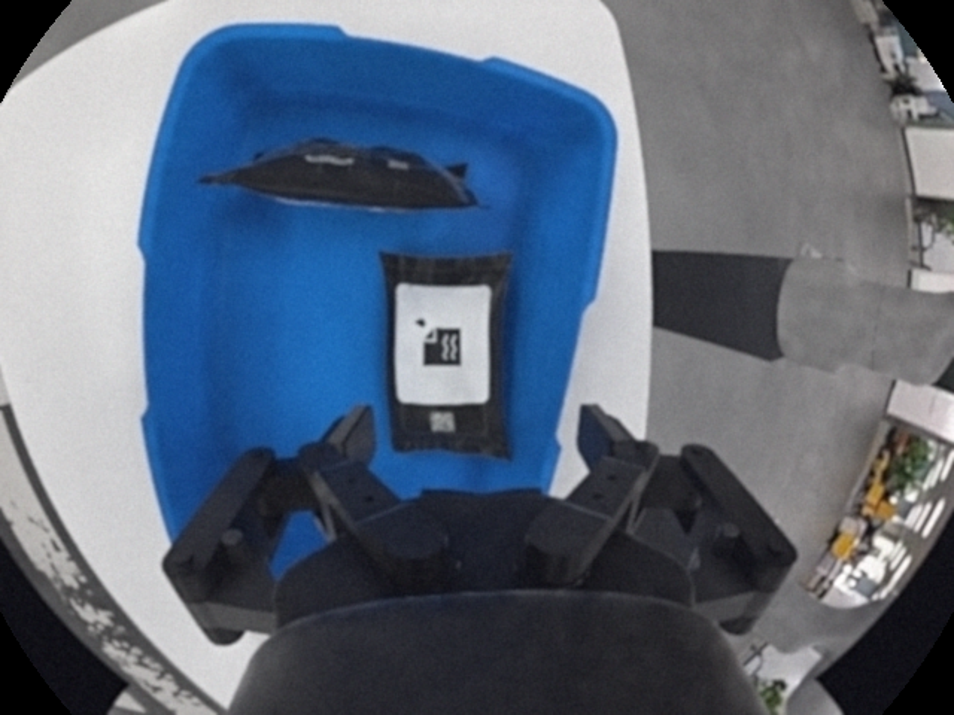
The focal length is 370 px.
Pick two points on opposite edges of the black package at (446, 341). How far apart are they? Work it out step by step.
True size ≈ 12.9 cm
Endpoints: (446, 256), (446, 451)
Size in pixels = 451 - 256 = 195 px
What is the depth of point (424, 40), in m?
0.192
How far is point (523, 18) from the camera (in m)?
0.204
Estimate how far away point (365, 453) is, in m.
0.134
